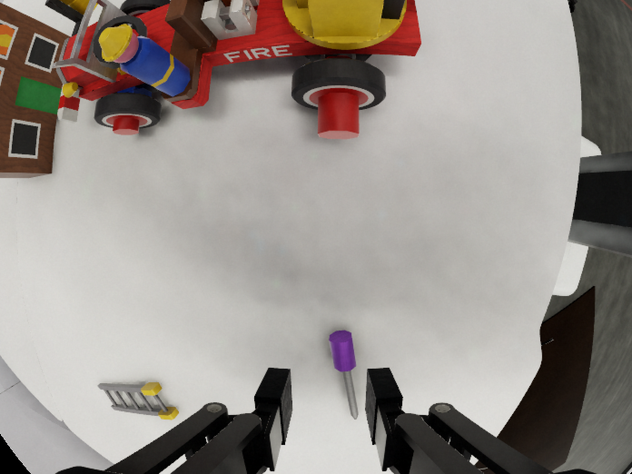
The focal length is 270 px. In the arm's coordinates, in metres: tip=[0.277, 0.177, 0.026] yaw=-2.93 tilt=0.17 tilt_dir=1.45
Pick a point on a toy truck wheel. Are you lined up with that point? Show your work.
Toy truck wheel: at (330, 81)
Spot straight below the gripper: (337, 301)
Gap right in the image ≈ -0.002 m
Gap up in the image ≈ 0.115 m
Image right, in the arm's axes = (cos(yaw), sin(yaw)) = (cos(-2.93), sin(-2.93)) = (-0.978, -0.210)
Image up, in the arm's axes = (-sin(yaw), cos(yaw)) = (0.210, -0.978)
Move = gap right × image right + gap up × image up = -0.002 × (-0.978, -0.210) + 0.115 × (0.210, -0.978) = (0.026, -0.112) m
New position = tip + move = (0.277, 0.177) + (0.026, -0.112) = (0.303, 0.065) m
Length of the move = √(0.026² + (-0.112)²) = 0.115 m
Lined up (within 0.02 m)? 0.115 ≥ 0.02, so no
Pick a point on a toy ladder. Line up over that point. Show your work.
Toy ladder: at (153, 388)
Spot straight below the gripper: (337, 301)
Gap right in the image ≈ -0.156 m
Gap up in the image ≈ -0.096 m
Image right, in the arm's axes = (cos(yaw), sin(yaw)) = (cos(-2.93), sin(-2.93)) = (-0.978, -0.210)
Image up, in the arm's axes = (-sin(yaw), cos(yaw)) = (0.210, -0.978)
Move = gap right × image right + gap up × image up = -0.156 × (-0.978, -0.210) + (-0.096) × (0.210, -0.978) = (0.132, 0.127) m
New position = tip + move = (0.277, 0.177) + (0.132, 0.127) = (0.409, 0.304) m
Length of the move = √(0.132² + 0.127²) = 0.183 m
Lined up to begin with (within 0.02 m)? 0.183 ≥ 0.02, so no
